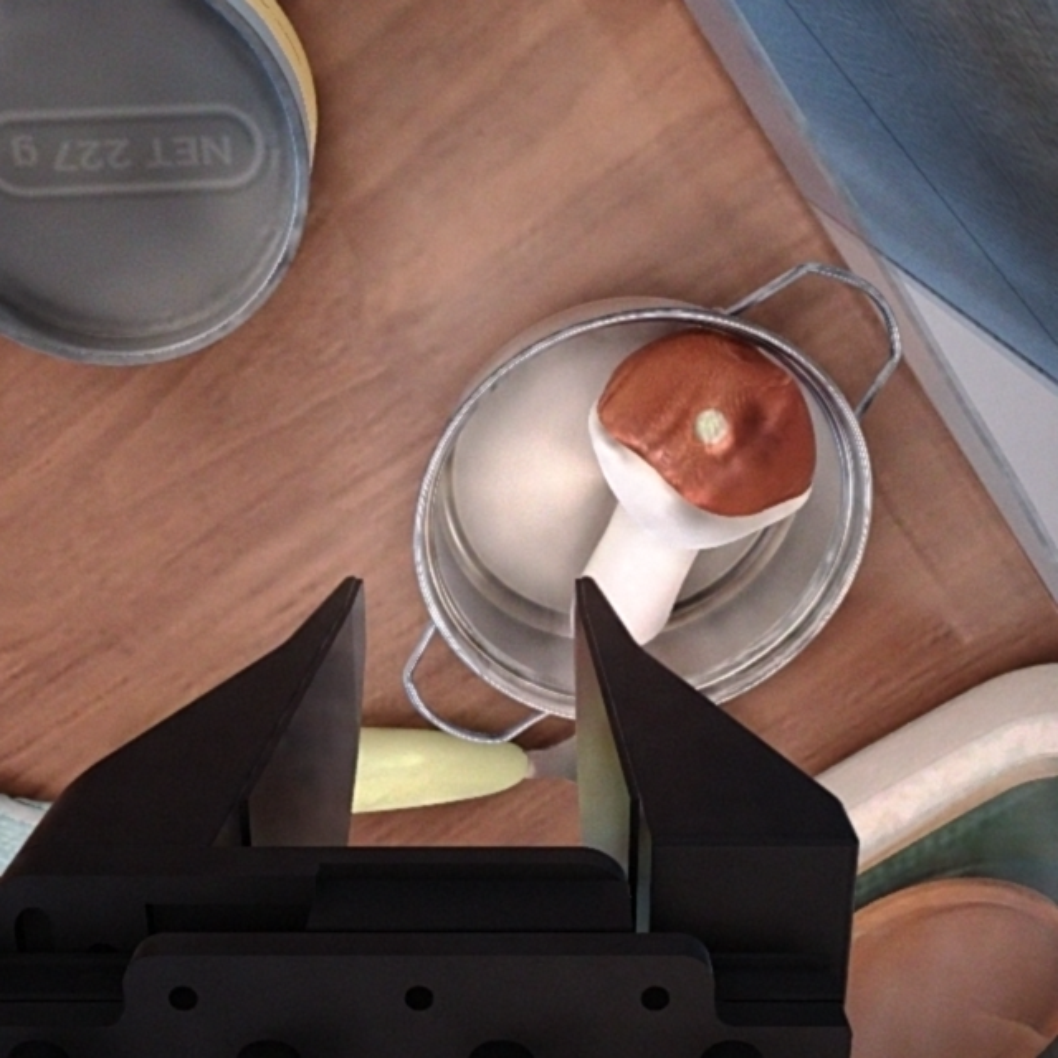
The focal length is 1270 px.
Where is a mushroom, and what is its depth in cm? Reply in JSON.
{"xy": [724, 468], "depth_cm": 24.7}
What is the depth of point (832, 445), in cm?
27.5
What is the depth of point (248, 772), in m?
0.136
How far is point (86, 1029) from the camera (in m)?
0.108
